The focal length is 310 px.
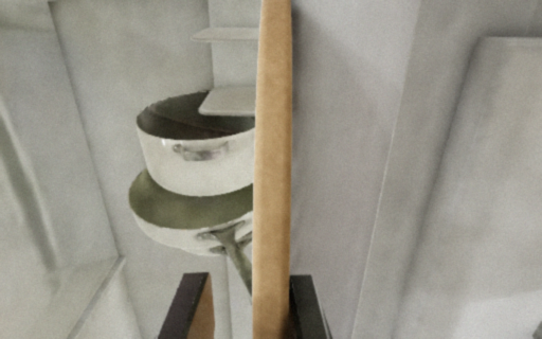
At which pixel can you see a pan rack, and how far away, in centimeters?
(240, 106), 59.8 centimeters

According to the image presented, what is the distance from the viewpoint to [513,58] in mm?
115

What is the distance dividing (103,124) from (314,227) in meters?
0.83

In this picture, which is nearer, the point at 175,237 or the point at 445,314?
the point at 445,314

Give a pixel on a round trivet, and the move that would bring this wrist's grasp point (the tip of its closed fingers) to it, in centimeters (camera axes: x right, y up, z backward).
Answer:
[273,139], offset (0.7, 4.5, 2.2)

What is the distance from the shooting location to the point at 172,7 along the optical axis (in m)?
0.69

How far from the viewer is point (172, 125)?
71.0 cm

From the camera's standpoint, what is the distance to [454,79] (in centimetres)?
13.8

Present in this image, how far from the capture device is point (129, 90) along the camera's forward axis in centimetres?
77.1

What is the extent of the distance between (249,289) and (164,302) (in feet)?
2.78

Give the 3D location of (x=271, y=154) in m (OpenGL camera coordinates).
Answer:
(0.000, 0.003, -0.069)

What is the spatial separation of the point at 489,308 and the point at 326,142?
14.9cm

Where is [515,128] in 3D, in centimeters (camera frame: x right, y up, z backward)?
(9.8, 1.6, -12.7)

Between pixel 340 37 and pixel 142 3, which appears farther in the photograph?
pixel 142 3

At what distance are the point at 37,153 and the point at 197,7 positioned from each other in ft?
1.51

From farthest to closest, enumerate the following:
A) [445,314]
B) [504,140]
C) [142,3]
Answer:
1. [142,3]
2. [445,314]
3. [504,140]

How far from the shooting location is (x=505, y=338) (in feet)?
0.61

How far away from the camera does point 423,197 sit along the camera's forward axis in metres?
0.17

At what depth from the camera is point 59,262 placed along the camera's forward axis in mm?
741
